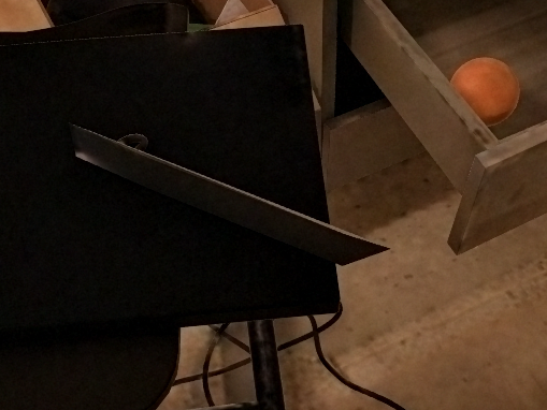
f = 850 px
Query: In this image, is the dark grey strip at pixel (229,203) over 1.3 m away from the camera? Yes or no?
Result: no
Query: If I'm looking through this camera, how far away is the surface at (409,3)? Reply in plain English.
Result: The surface at (409,3) appears at a camera distance of 1.101 m.
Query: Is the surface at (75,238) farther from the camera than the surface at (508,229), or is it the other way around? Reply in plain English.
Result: Seen from the camera, of the surface at (75,238) and the surface at (508,229) the further one is the surface at (508,229).
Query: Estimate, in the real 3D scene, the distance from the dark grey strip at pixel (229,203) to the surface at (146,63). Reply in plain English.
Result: The surface at (146,63) lies at a distance from the dark grey strip at pixel (229,203) of about 0.165 m.
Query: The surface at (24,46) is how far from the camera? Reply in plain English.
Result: The z-distance from the camera to the surface at (24,46) is 0.673 m.
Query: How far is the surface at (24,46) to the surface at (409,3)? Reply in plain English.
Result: A string stretched from the surface at (24,46) to the surface at (409,3) would measure 0.585 m.
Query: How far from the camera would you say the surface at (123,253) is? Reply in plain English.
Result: In camera coordinates, the surface at (123,253) has a depth of 0.559 m.
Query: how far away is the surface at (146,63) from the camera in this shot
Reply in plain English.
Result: The range from the camera to the surface at (146,63) is 0.659 m.
